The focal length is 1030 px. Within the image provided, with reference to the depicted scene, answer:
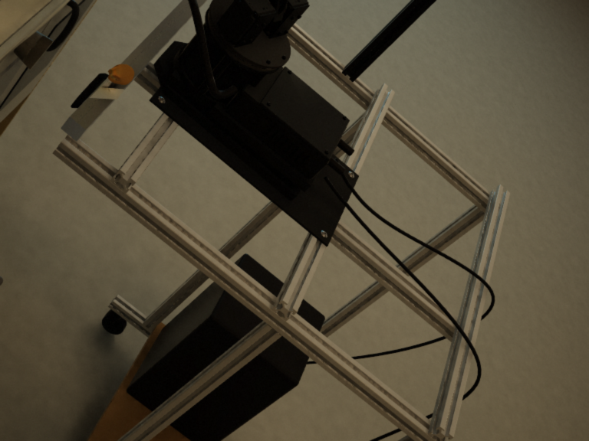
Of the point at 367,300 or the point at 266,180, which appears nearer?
the point at 266,180

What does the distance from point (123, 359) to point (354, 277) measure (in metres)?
0.683

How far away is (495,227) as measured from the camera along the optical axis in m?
1.366

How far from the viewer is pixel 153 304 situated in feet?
6.297

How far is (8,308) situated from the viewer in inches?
67.85

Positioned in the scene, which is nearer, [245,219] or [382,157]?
[245,219]

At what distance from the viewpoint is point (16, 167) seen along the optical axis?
190.0 cm

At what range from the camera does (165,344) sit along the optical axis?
1.653 metres

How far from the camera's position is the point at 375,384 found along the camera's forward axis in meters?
1.085

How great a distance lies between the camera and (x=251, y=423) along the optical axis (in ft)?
6.256

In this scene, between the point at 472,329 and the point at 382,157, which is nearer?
the point at 472,329

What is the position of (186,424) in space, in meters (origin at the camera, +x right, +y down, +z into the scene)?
(-0.174, 0.331, 1.664)

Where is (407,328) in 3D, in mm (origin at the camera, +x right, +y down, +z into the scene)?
(257, 247, 2336)

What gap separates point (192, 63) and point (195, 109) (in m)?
0.051

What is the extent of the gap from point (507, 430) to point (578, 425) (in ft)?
0.922

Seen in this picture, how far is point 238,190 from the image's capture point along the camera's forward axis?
2242 millimetres

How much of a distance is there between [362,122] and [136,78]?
323 mm

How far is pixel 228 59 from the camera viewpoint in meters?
1.039

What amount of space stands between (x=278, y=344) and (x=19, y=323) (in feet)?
1.530

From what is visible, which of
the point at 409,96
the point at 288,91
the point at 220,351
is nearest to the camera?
the point at 288,91

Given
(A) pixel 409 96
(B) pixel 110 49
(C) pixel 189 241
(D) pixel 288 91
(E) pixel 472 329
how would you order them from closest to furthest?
(C) pixel 189 241 → (D) pixel 288 91 → (E) pixel 472 329 → (B) pixel 110 49 → (A) pixel 409 96

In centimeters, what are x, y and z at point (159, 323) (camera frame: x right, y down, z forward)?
(-23.4, 17.9, 178.7)

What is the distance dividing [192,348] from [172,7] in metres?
1.156
